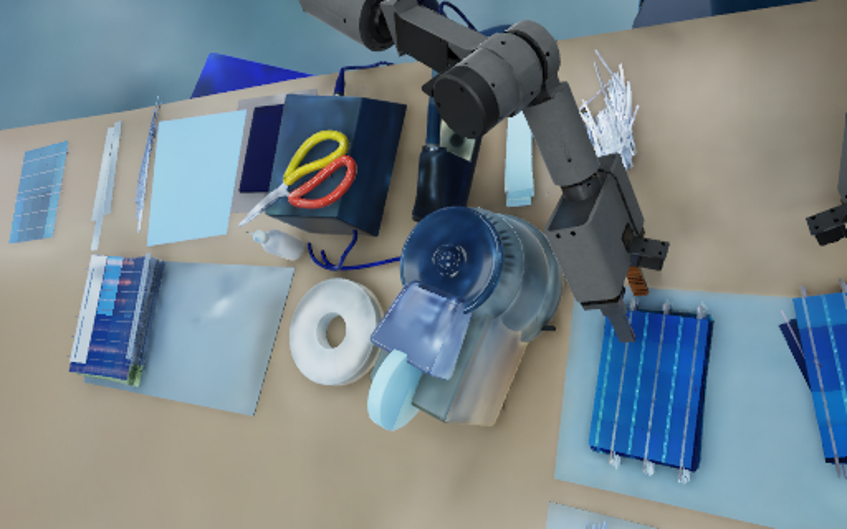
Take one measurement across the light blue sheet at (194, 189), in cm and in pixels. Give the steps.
True span ≈ 23.8 cm
Endpoints: (190, 239), (202, 115)
Apparent span = √((202 − 190)² + (239 − 115)²) = 125 px
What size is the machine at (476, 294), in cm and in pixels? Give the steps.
True span ≈ 24.2 cm
Endpoints: (432, 416), (506, 215)
Apparent span = √((506 − 432)² + (416 − 215)²) = 214 px
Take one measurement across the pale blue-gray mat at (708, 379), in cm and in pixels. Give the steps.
True span ≈ 23.4 cm
Endpoints: (699, 510), (714, 293)
Apparent span = √((714 − 699)² + (510 − 293)²) = 218 px
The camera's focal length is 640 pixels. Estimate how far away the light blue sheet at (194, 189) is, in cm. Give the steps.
Distance from the camera = focal length × true span / apparent span = 640 × 23.8 / 125 = 121.9 cm
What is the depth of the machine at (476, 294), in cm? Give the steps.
Distance from the camera = focal length × true span / apparent span = 640 × 24.2 / 214 = 72.4 cm
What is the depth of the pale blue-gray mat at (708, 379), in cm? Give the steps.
Distance from the camera = focal length × true span / apparent span = 640 × 23.4 / 218 = 68.7 cm
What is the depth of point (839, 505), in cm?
61.7
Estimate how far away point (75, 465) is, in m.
1.158
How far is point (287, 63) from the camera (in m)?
2.182
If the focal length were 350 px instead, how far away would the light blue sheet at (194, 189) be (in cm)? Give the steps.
Distance from the camera = focal length × true span / apparent span = 350 × 23.8 / 125 = 66.6 cm
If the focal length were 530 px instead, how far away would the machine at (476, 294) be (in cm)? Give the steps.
Distance from the camera = focal length × true span / apparent span = 530 × 24.2 / 214 = 59.9 cm
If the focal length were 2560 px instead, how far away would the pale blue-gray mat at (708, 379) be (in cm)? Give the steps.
Distance from the camera = focal length × true span / apparent span = 2560 × 23.4 / 218 = 274.8 cm
